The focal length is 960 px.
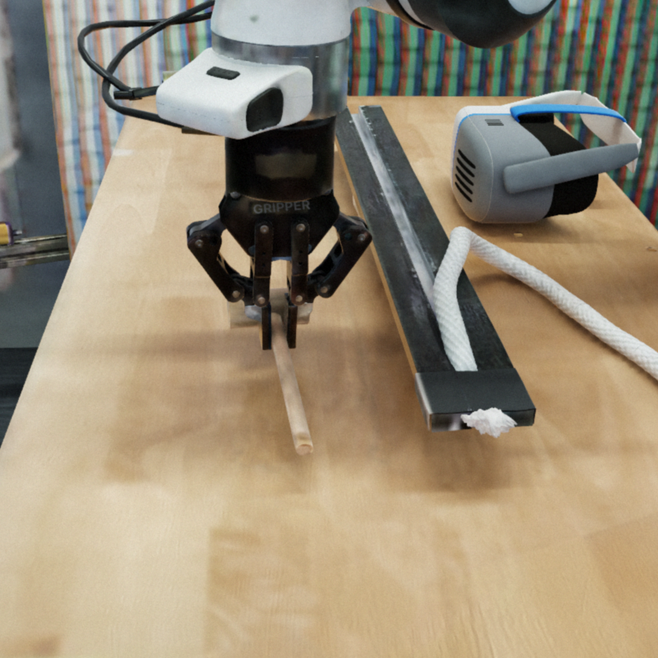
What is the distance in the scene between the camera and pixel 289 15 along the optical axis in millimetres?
575

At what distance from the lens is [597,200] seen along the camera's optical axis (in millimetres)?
1092

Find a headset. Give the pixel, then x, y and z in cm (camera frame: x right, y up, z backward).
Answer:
(494, 158), at (16.4, 16.8, -96.2)

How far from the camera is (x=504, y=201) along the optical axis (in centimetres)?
97.6

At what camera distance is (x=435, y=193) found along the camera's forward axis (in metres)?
1.100

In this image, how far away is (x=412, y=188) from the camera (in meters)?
0.951

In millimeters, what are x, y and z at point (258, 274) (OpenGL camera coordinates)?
(-49, 38, -681)

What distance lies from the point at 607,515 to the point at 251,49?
1.192ft

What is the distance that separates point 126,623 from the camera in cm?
51.8

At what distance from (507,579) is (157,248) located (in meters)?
0.532

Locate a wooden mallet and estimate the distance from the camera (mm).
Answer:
[294, 407], 641 mm

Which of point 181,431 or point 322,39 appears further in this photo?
point 181,431

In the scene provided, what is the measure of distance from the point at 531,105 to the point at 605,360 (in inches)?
14.19

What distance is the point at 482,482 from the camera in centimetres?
63.6

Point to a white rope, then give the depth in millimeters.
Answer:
(458, 341), 668 millimeters

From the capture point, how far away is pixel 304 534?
0.586m

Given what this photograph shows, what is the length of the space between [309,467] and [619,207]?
59.1 cm

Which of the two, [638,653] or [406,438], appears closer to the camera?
[638,653]

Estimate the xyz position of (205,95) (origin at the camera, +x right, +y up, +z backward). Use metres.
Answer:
(-0.072, 0.135, -0.567)

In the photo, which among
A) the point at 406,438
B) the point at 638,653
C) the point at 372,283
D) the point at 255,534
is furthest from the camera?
the point at 372,283
